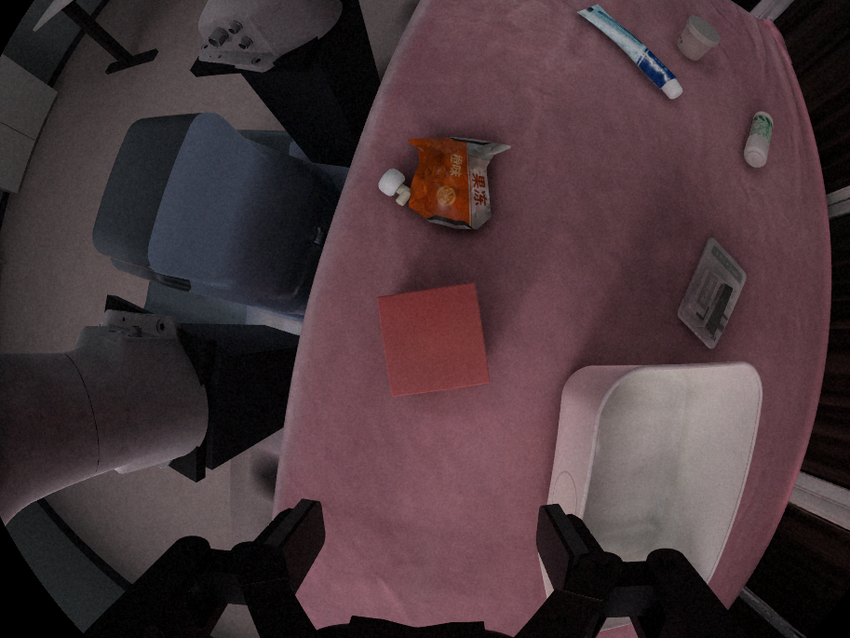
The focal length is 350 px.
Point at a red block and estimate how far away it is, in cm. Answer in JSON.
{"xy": [431, 330], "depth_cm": 24.3}
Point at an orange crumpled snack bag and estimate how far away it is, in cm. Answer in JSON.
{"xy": [436, 195], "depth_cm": 29.4}
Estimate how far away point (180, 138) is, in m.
0.302
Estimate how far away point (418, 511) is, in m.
0.290
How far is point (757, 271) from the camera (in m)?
0.315
